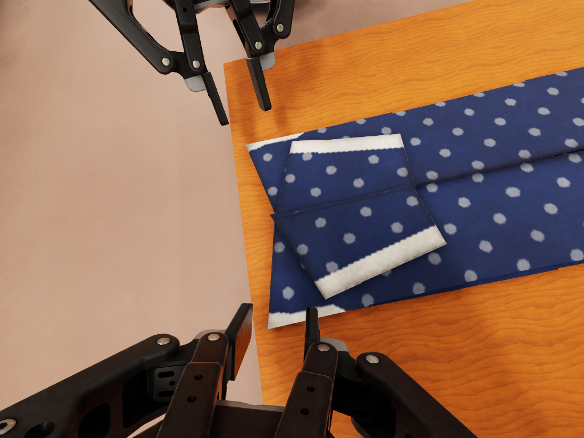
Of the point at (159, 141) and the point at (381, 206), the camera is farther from the point at (159, 141).
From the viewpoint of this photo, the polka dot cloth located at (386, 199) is 0.227 metres away.
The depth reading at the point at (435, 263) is 0.207 metres.
